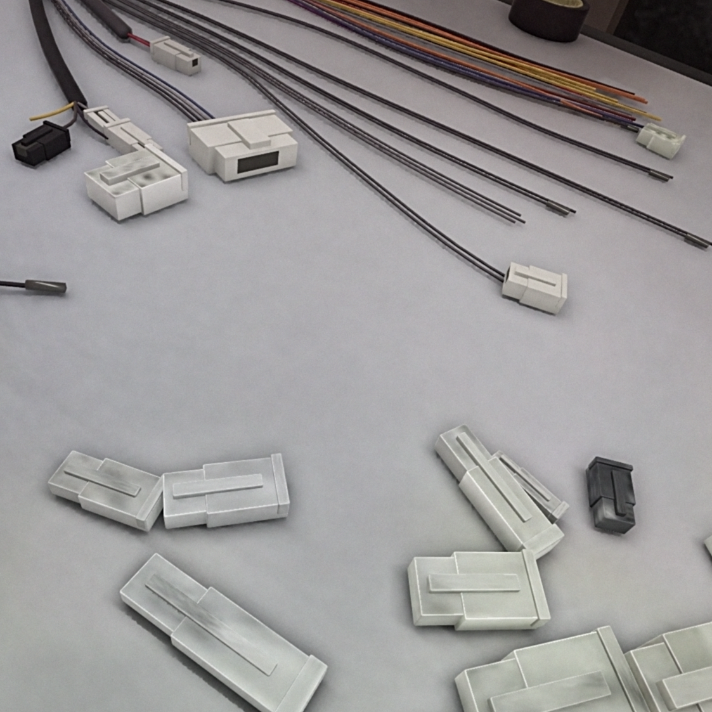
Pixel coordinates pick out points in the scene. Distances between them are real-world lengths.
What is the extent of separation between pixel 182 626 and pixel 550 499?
0.082 meters

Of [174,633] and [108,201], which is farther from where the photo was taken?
[108,201]

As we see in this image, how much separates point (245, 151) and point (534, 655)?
0.565ft

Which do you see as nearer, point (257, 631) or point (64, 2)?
point (257, 631)

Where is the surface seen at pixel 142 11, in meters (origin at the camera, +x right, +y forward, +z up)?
(-0.099, 0.280, 0.161)

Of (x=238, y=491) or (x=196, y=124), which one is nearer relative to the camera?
(x=238, y=491)

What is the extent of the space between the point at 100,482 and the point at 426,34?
1.000 feet

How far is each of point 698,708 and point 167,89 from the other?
25.5 cm

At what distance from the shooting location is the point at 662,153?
28.3 centimetres

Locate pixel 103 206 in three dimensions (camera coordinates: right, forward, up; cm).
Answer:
(-7.7, 18.0, 4.5)

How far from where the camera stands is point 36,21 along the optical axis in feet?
0.801

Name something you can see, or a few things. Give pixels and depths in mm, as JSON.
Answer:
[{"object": "light grey connector", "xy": [122, 496], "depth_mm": 116}, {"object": "large white connector", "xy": [217, 142], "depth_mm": 200}]

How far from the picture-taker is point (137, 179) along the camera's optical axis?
0.588 ft

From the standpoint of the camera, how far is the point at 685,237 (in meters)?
0.233

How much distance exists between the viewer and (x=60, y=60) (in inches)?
8.89

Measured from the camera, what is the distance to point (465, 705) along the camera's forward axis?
10.3 cm

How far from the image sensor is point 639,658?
0.106m

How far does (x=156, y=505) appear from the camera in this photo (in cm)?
11.6
